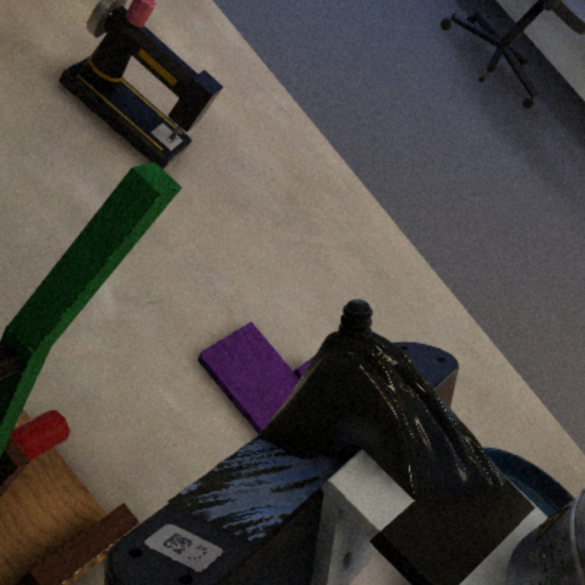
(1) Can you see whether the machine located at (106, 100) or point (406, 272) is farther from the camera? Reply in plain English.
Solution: Farther: point (406, 272)
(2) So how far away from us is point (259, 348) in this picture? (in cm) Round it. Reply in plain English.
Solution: It's roughly 61cm from the lens.
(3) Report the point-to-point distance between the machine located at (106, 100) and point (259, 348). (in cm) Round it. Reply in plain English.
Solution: They're about 24cm apart.
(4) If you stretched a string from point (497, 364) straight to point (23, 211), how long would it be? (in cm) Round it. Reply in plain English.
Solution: approx 50cm
